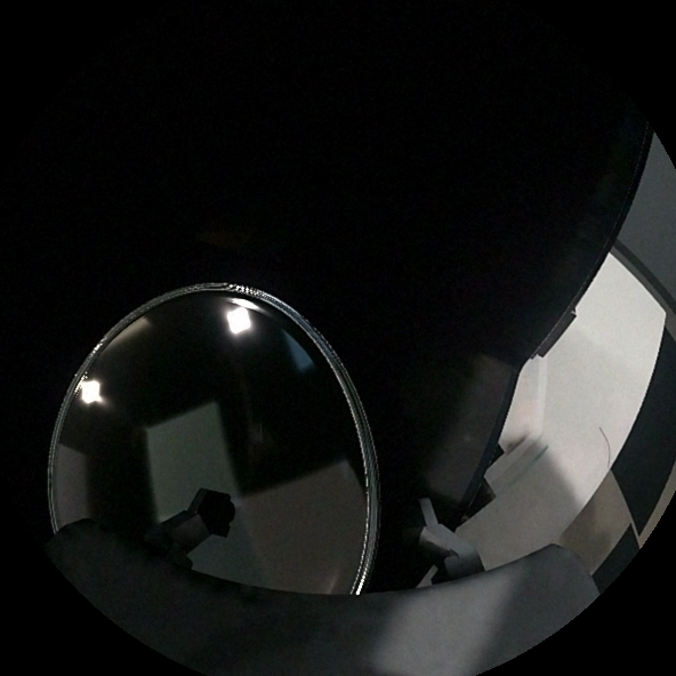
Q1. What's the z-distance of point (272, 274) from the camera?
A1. 22.9 centimetres

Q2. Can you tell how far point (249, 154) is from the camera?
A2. 13.7 centimetres

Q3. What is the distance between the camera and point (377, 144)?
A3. 9.2 centimetres

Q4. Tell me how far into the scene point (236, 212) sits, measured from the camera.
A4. 20.1 centimetres

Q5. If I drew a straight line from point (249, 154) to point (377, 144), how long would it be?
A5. 9.9 centimetres

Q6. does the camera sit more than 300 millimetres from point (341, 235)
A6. no

